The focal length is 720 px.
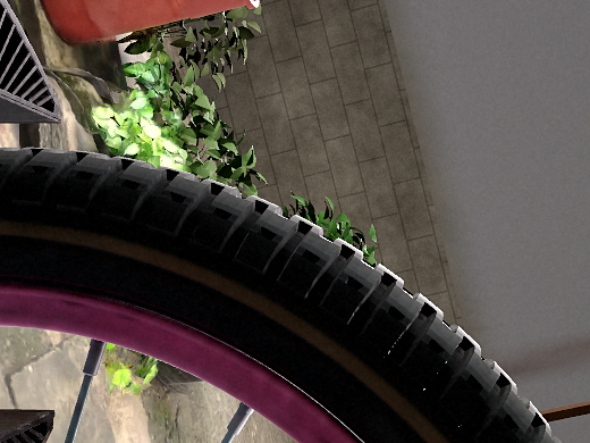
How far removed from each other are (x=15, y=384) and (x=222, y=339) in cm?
171.6

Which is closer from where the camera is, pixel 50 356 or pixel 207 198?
pixel 207 198

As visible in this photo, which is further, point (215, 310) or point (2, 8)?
point (215, 310)

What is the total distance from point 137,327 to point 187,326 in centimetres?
1.4

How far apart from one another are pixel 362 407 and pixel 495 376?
37 millimetres

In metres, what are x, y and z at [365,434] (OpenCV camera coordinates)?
(0.019, 0.056, 0.189)

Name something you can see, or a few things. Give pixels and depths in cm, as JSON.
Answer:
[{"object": "pink rimmed bicycle wheel", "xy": [79, 233], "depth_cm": 19.2}]

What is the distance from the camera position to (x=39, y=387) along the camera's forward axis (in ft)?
6.08

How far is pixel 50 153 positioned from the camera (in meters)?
0.21

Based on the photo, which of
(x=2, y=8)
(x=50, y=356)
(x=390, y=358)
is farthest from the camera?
(x=50, y=356)

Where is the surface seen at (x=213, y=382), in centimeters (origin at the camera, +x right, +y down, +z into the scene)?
(-2.2, 4.4, 19.8)

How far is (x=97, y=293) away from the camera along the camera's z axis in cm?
20.0

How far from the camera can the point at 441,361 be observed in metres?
0.18

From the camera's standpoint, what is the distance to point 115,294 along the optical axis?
0.20 metres

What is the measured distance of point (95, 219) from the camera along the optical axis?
0.632ft

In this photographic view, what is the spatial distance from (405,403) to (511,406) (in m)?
0.03

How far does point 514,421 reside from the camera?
0.604ft

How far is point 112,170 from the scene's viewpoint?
20.4 centimetres
